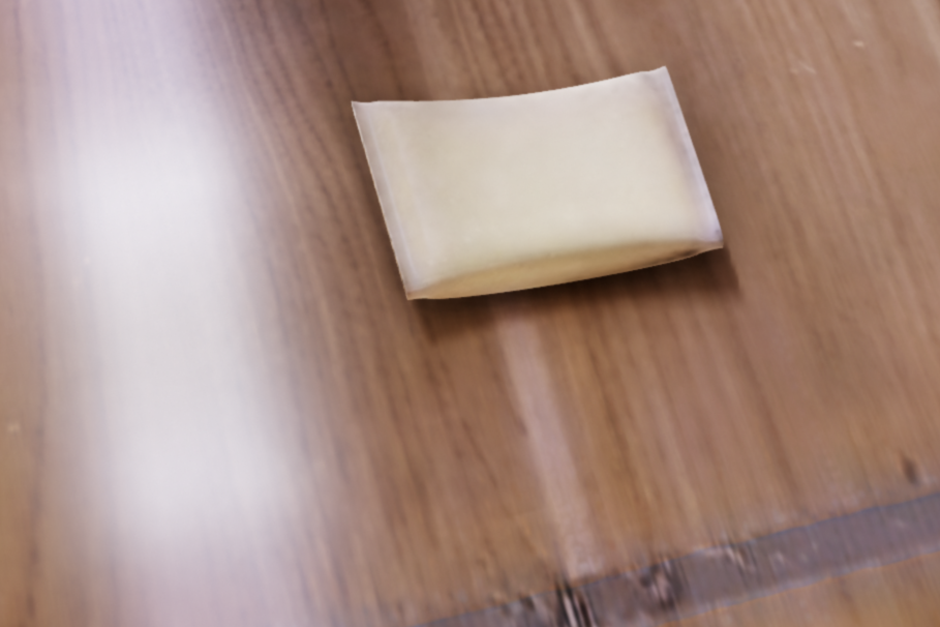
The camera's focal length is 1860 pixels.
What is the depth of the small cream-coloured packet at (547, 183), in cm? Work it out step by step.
Physical span ≈ 10.6 cm
Edge pixels: (379, 202), (700, 166)
Apparent span = √((700 − 379)² + (202 − 166)²) = 323 px
Distance from the camera = focal length × physical span / apparent span = 1860 × 10.6 / 323 = 61.0 cm
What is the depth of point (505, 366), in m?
0.610
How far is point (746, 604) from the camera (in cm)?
56.8
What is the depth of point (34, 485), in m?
0.598
